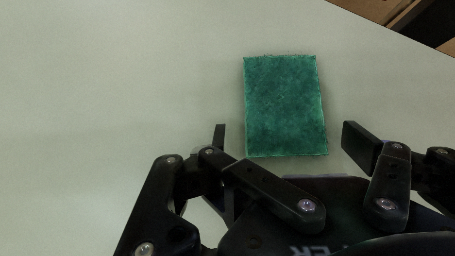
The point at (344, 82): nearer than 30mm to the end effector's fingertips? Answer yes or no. no
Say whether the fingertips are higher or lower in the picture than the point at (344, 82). lower
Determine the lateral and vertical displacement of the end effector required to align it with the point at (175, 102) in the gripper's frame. left: 86mm / up: 14mm
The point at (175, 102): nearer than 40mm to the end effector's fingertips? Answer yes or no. no
